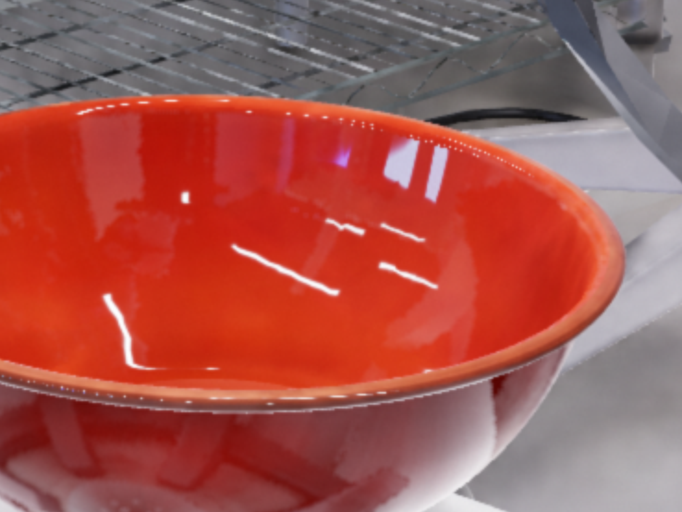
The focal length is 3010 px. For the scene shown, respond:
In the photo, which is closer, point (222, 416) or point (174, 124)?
point (222, 416)

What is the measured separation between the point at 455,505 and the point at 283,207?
0.075 metres

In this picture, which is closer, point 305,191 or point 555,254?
point 555,254

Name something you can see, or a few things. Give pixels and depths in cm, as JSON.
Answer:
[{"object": "red bowl", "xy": [91, 287], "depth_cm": 65.0}]

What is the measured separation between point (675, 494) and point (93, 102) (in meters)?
1.031

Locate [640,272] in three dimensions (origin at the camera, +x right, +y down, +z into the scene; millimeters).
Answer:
(157, 9, 1573)

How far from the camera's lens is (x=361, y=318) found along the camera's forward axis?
2.130ft

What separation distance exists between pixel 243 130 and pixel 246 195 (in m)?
0.014

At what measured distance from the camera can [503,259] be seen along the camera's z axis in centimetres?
63.0

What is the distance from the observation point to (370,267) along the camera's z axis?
65.2 cm

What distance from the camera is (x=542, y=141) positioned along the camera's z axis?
177.0 cm

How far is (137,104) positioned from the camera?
25.84 inches

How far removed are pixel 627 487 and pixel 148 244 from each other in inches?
40.21

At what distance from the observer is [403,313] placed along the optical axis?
0.645 m

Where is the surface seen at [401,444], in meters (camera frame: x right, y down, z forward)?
(0.011, 0.034, 0.540)

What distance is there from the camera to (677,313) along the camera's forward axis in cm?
188.0

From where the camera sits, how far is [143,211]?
657mm

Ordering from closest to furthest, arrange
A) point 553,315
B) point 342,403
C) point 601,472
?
1. point 342,403
2. point 553,315
3. point 601,472
